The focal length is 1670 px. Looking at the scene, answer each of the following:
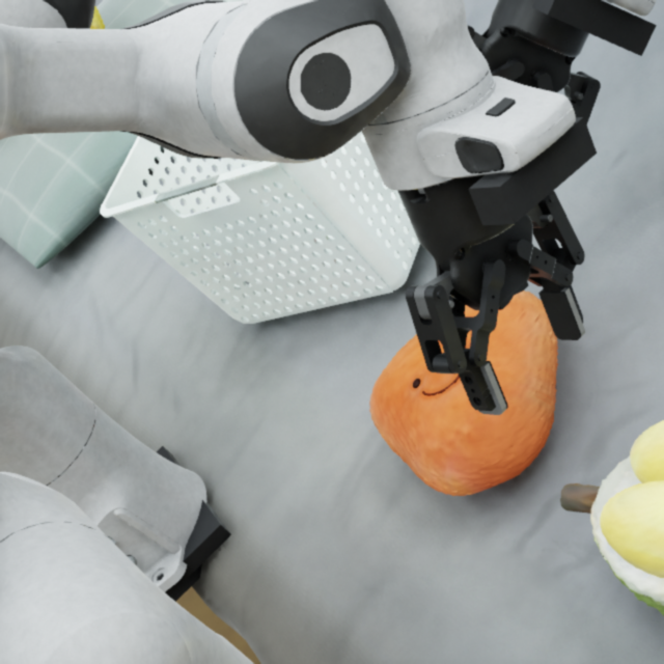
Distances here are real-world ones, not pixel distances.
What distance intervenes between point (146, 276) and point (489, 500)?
718 mm

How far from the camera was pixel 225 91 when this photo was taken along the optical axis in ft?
3.12

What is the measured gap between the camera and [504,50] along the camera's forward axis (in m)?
1.29

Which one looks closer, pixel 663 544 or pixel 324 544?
pixel 663 544

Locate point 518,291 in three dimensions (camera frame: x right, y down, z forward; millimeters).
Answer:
(122, -27, 1093)

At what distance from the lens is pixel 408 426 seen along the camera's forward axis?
132.9 centimetres

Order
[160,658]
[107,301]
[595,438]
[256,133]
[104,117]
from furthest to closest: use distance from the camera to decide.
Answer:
[107,301], [595,438], [104,117], [256,133], [160,658]

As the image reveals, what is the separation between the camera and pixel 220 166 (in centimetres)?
174.4

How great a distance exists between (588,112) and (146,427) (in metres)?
0.62

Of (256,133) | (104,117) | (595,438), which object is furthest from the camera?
(595,438)

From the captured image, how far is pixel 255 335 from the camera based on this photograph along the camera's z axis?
5.614ft

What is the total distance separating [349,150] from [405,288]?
15.2 centimetres

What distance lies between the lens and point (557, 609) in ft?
4.02

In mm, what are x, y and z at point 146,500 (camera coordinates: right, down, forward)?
(-166, 151, 1504)

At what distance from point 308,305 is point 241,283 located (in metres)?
0.07

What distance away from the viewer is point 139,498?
4.916 feet

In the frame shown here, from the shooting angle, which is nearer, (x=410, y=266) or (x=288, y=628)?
(x=288, y=628)

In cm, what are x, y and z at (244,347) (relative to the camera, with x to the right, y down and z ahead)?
(-9.0, 1.5, 171.0)

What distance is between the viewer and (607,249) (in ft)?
4.77

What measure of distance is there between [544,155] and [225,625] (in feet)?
4.81

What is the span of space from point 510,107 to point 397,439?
0.41 metres

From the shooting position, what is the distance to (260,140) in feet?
3.13
